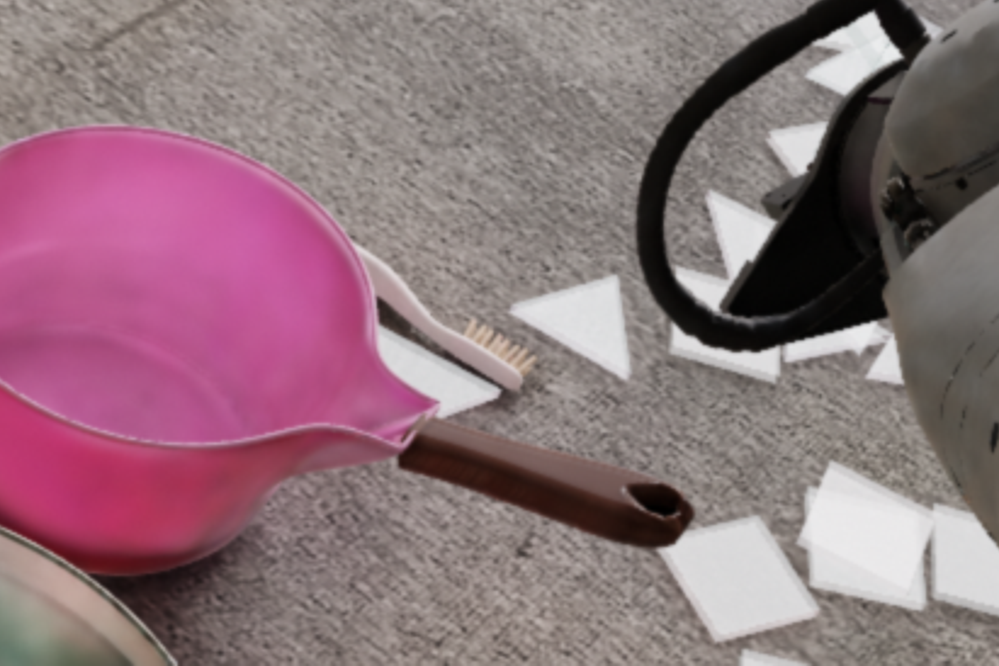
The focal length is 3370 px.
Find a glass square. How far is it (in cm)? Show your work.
Position in the image: (888, 535)
Edges: (812, 501), (921, 556)
Apparent size = √((921 - 812)² + (556 - 501)²) = 122 px
True size ≈ 5.0 cm
Depth = focal length · true size / apparent size = 3370 · 5.0 / 122 = 138.1 cm
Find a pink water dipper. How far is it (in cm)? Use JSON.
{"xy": [127, 373], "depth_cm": 131.0}
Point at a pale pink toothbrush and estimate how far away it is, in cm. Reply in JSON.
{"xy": [501, 373], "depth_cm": 137.6}
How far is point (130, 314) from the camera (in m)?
1.325
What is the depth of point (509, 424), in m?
1.368
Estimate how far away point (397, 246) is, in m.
1.421
